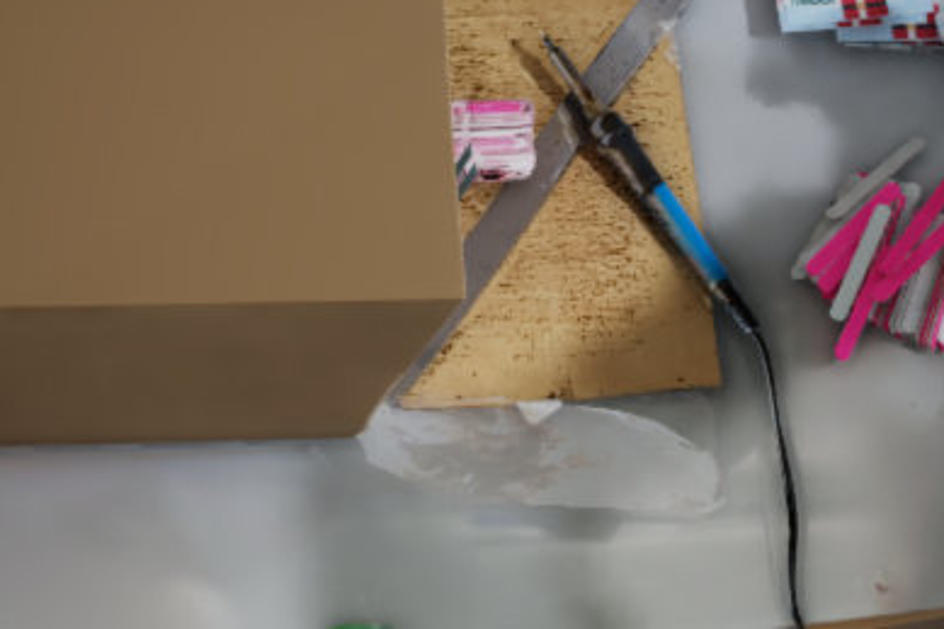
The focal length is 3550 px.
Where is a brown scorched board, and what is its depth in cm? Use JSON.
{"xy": [588, 307], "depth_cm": 205.6}
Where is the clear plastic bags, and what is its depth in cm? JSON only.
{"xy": [542, 440], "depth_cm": 200.4}
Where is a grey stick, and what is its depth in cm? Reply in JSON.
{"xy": [891, 161], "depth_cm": 210.7}
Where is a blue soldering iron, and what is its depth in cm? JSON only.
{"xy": [605, 134], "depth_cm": 208.0}
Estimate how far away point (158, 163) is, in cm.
175.9
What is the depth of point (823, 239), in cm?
208.2
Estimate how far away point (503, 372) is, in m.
2.034
